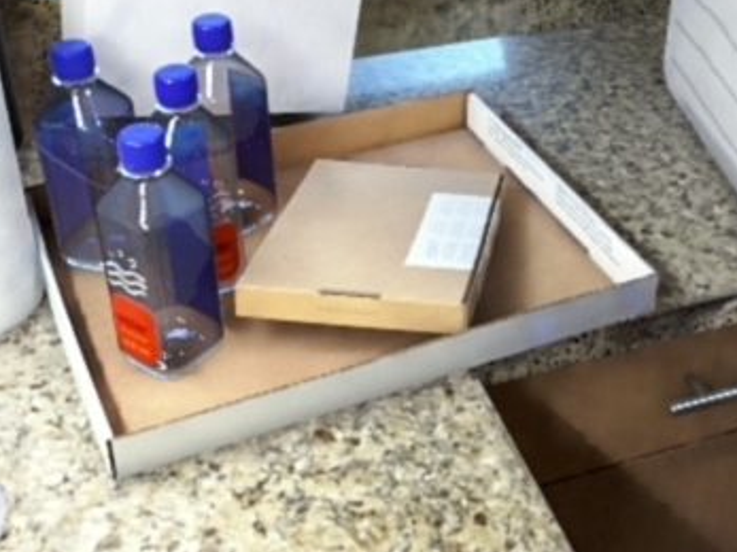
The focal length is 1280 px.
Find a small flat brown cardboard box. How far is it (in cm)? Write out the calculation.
Position in the image: (442, 230)
Edge pixels: (265, 237), (490, 254)
Apparent span = sqrt((490 - 265)^2 + (254 - 237)^2) = 226 px
Real span ≈ 16.8 cm
Distance = focal length * real span / apparent span = 1280 * 16.8 / 226 = 95.2 cm
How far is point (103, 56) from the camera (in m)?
1.05
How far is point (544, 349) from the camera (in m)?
0.95
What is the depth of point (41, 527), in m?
0.78
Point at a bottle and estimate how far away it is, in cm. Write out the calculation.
Position in the image: (151, 296)
Edge pixels: (106, 277), (214, 259)
Apparent span = sqrt((214 - 106)^2 + (277 - 259)^2) = 109 px
Real span ≈ 7.1 cm
Distance = focal length * real span / apparent span = 1280 * 7.1 / 109 = 83.4 cm
